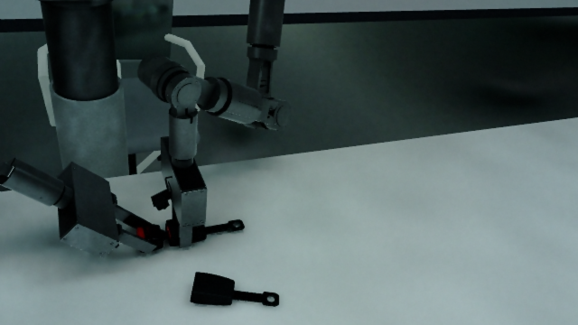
The picture puts point column 157, row 126 at a depth of 180.7 centimetres.
Point column 504, row 218 appears at a camera distance of 120.7 centimetres.
The estimated depth of point column 494, row 253 from the camera is 111.0 centimetres.
Point column 177, row 101 has a depth from the camera of 81.8 centimetres.
Between point column 64, row 200 and point column 163, row 4, the one that lies farther from the camera is point column 163, row 4.
In the real scene, point column 95, row 306 and point column 504, row 218 are separated by 90.4 centimetres, point to point.
Seen from the camera, point column 95, row 306 lies at a depth of 87.6 centimetres.
